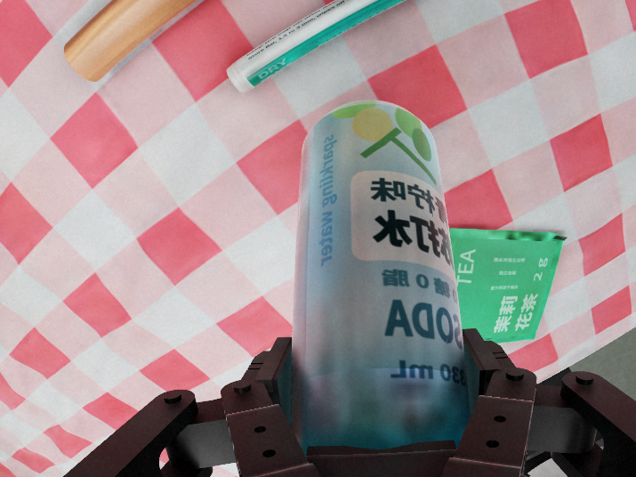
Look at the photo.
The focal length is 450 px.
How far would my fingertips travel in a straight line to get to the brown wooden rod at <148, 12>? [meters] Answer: 0.175 m
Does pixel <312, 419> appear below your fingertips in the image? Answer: yes
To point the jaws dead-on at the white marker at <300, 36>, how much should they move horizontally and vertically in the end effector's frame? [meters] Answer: left by 0.034 m and up by 0.129 m
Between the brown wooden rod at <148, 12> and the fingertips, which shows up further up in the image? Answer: the brown wooden rod at <148, 12>
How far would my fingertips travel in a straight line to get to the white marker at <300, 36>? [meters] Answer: 0.146 m
